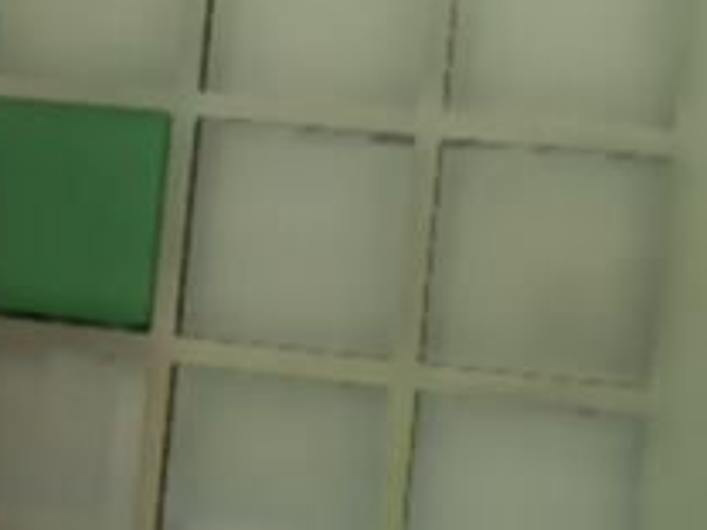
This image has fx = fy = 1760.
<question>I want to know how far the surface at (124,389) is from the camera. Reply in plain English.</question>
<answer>Depth: 8.3 inches.</answer>
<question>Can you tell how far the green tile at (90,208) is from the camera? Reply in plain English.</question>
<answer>I'd say 8.2 inches.</answer>
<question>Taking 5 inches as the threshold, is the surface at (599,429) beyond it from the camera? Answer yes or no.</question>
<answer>yes</answer>
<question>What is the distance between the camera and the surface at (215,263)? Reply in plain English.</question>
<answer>I'd say 8.2 inches.</answer>
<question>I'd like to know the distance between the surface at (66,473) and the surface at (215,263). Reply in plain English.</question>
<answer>The distance is about 1.2 inches.</answer>
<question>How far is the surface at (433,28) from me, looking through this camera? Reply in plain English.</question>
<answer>Maybe 7.9 inches.</answer>
